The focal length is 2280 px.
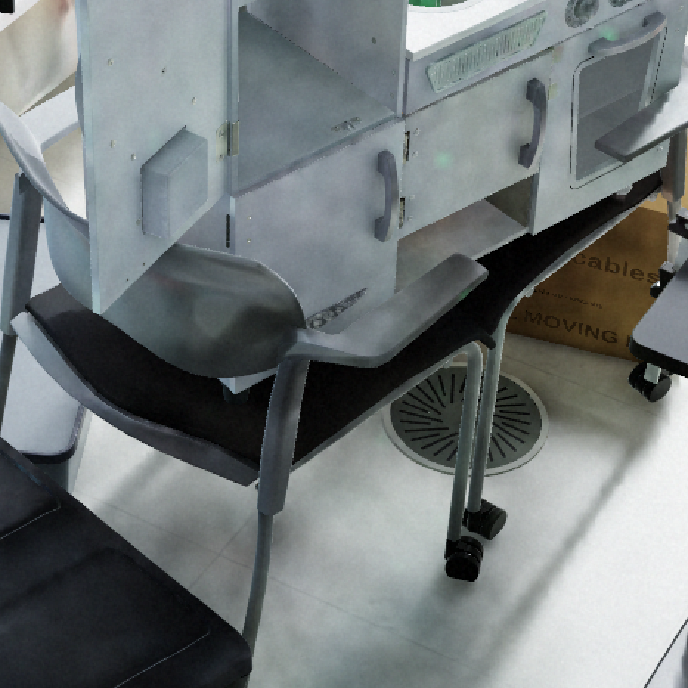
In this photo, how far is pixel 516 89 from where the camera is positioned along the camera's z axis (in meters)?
2.771

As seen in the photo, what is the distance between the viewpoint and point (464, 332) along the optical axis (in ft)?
9.471

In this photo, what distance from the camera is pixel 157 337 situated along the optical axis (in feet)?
8.704

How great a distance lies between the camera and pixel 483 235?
2.951 metres

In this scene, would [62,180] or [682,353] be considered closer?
[682,353]

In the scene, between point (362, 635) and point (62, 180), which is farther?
point (62, 180)

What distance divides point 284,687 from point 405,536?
33.3 centimetres

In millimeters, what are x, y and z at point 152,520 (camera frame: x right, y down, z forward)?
(-272, 251, 3241)

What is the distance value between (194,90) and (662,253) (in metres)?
1.201

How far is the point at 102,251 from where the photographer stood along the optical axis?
231.8 cm

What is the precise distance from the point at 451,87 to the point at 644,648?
2.876 feet

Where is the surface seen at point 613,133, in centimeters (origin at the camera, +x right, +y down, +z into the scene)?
(34.3, -26.8, 289.9)

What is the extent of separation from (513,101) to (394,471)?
2.474 feet

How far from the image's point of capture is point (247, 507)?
3.271 metres

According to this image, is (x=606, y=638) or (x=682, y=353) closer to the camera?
(x=682, y=353)

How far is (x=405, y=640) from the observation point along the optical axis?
309.2 centimetres

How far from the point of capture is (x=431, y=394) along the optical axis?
11.395 feet
